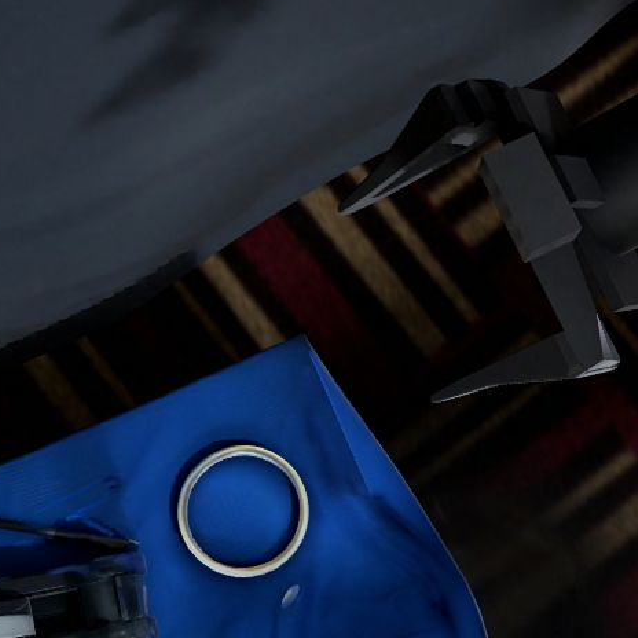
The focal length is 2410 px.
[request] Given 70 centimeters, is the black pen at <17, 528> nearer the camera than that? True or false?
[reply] False.
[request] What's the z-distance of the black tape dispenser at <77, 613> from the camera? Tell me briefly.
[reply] Estimated at 165 centimeters.
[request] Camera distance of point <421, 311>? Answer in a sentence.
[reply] The camera is 199 centimeters from point <421, 311>.
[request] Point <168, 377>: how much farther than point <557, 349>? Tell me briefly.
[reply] About 98 centimeters.
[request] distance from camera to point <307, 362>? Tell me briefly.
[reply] 169 centimeters or so.
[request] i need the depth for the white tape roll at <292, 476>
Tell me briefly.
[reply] Roughly 166 centimeters from the viewpoint.
